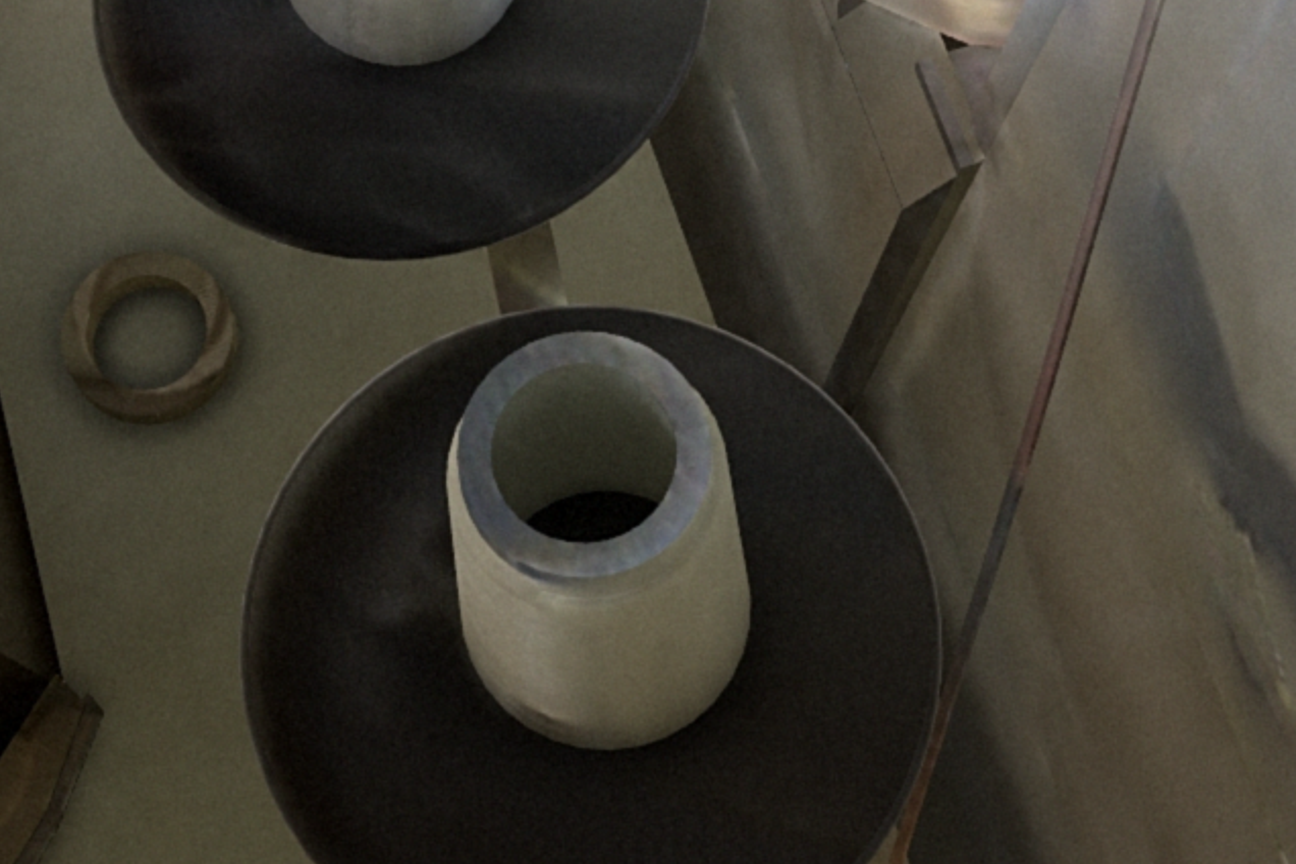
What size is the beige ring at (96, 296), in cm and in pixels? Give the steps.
Actual size ~ 5.6 cm
Edge pixels: (77, 385), (222, 289)
Size in pixels = sqrt((222 - 77)**2 + (385 - 289)**2) = 174 px
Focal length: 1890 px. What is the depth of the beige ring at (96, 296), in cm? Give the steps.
Depth = focal length * actual size / size in pixels = 1890 * 5.6 / 174 = 60.8 cm
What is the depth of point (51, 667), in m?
0.604
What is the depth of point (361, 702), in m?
0.348
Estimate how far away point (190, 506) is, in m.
0.606
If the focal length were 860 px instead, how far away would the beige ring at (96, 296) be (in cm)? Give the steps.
Depth = focal length * actual size / size in pixels = 860 * 5.6 / 174 = 27.7 cm
